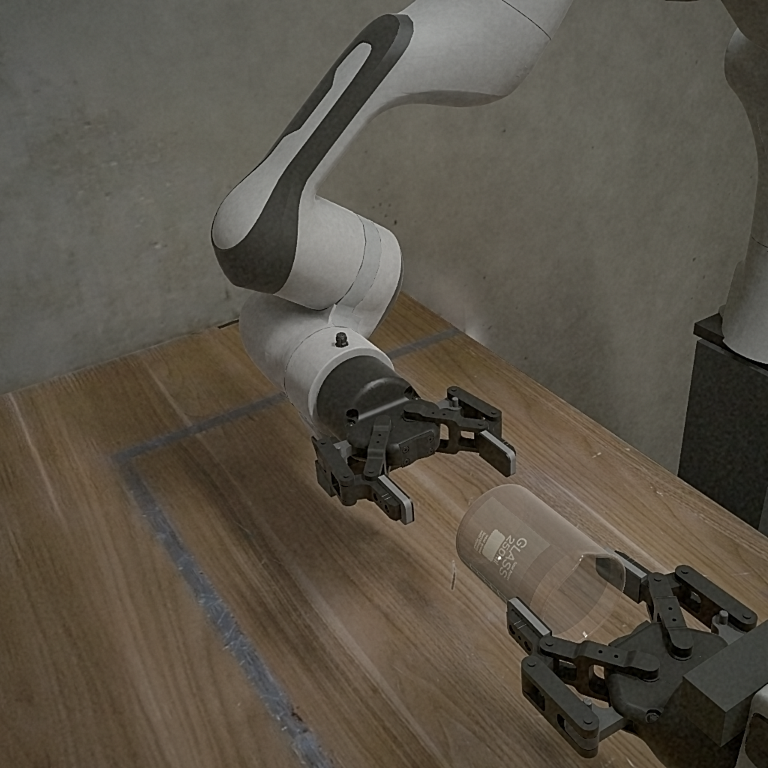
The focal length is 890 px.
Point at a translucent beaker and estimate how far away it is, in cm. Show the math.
Pixel: (570, 585)
Edges: (467, 510), (609, 615)
Span in pixels = √((609 - 467)² + (615 - 510)²) = 177 px
Real span ≈ 11.6 cm
Depth = focal length · real span / span in pixels = 890 · 11.6 / 177 = 58.3 cm
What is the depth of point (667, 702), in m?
0.469
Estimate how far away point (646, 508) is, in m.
0.889
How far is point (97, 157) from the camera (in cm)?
109.6
